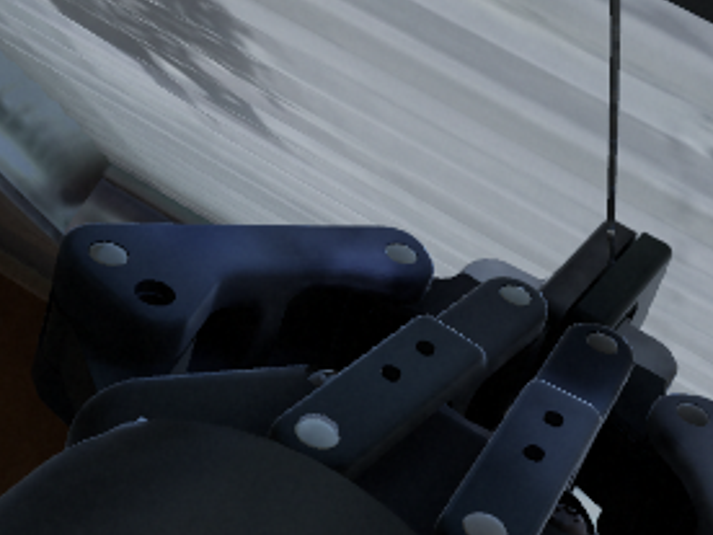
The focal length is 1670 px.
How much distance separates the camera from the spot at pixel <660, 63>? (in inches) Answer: 11.5 in
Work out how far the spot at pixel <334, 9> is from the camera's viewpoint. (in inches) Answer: 14.8 in
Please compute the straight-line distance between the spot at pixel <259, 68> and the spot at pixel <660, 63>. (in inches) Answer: 7.3 in
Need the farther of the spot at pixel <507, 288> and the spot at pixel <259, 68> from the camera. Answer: the spot at pixel <259, 68>
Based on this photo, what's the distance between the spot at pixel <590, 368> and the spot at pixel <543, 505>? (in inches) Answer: 1.5 in
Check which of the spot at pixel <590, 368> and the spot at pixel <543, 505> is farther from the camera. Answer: the spot at pixel <590, 368>
